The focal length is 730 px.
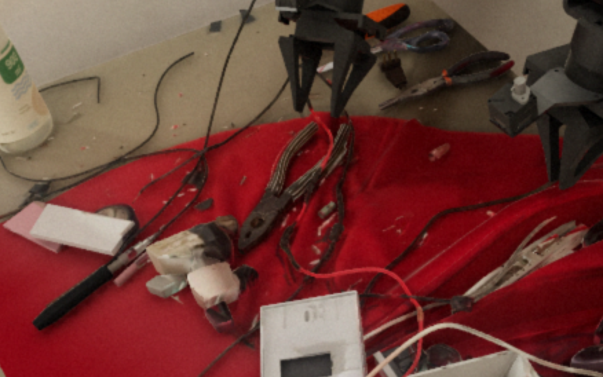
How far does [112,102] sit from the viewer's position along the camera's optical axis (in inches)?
41.46

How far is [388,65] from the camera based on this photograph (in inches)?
36.73

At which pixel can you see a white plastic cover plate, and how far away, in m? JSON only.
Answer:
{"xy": [326, 317], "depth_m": 0.638}

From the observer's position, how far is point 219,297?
2.287 feet

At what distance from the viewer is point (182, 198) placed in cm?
85.2

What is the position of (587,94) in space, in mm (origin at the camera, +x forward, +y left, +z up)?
(545, -207, 67)

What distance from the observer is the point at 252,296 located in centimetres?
70.5

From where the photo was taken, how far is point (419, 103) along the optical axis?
2.938ft

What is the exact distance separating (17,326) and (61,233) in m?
0.115

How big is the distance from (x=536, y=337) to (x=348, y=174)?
0.966 feet

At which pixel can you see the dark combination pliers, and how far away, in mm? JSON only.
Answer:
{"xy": [262, 223], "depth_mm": 772}

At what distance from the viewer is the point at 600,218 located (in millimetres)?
681

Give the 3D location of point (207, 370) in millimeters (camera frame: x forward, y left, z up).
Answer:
(647, 86, -166)

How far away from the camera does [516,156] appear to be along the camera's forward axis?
0.786 m
